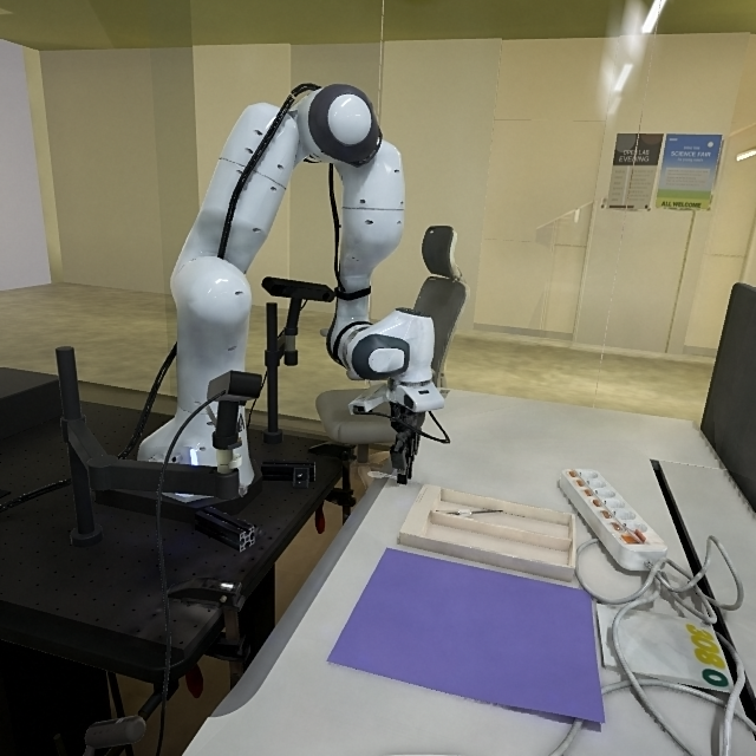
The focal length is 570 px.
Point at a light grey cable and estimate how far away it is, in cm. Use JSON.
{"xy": [728, 749], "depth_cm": 59.2}
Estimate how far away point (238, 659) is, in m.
0.774
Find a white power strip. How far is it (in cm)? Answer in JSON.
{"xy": [643, 546], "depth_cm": 90.9}
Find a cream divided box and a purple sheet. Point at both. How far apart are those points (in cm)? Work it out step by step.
Cream divided box: pixel (534, 551), depth: about 96.5 cm
Purple sheet: pixel (436, 607), depth: about 81.8 cm
Gap in the image plane: about 18.4 cm
Depth gap = 96.5 - 81.8 = 14.7 cm
Straight-line distance = sqrt(gap in the image plane^2 + depth gap^2) = sqrt(18.4^2 + 14.7^2) = 23.6 cm
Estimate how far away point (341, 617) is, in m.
0.794
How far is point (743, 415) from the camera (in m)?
1.283
